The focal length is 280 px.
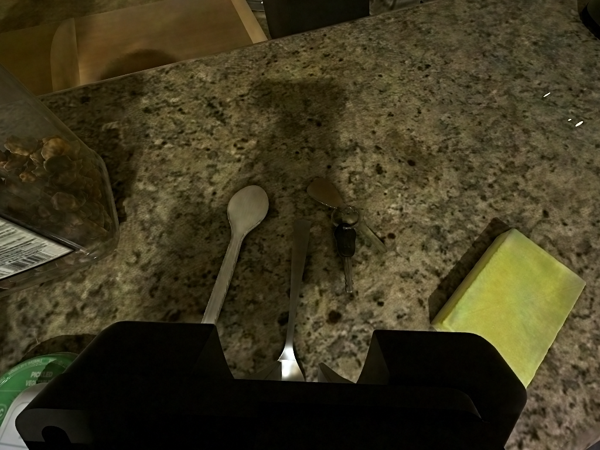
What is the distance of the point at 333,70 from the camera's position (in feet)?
1.124

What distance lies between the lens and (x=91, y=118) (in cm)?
30.1

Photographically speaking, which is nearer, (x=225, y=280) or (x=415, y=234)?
(x=225, y=280)

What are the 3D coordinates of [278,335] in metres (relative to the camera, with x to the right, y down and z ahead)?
(-0.018, 0.088, 0.224)

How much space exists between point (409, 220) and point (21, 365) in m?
0.323

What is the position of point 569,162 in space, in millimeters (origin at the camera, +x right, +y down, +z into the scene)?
(290, -67, 302)

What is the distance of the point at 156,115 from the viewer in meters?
0.305

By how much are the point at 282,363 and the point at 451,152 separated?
0.270 meters

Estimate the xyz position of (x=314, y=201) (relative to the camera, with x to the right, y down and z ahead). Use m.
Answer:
(0.015, -0.023, 0.272)

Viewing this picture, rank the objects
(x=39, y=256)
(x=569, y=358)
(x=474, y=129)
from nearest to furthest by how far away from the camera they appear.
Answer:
(x=39, y=256), (x=569, y=358), (x=474, y=129)

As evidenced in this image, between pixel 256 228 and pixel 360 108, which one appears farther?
pixel 360 108

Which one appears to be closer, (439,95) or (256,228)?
(256,228)

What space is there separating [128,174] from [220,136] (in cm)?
9.8

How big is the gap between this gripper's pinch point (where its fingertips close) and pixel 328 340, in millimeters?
80

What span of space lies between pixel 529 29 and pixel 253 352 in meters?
0.543

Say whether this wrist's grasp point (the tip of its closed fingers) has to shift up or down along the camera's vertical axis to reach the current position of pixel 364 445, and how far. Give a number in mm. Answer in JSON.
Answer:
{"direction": "up", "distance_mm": 51}

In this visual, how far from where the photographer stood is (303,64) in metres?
0.345

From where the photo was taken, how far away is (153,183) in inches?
10.75

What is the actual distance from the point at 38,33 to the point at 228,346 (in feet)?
2.111

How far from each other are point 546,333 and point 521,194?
140mm

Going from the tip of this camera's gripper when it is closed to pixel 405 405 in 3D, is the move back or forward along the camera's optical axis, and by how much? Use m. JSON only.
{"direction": "back", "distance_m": 0.113}

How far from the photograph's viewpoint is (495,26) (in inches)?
15.30

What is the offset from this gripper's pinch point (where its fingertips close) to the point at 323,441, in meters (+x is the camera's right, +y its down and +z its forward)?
(0.003, -0.051, -0.116)

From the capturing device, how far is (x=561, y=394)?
21.5 cm

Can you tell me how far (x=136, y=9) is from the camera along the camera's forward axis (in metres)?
0.521

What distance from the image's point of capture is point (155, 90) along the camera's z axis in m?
0.319

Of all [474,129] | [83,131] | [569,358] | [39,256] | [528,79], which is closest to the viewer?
[39,256]
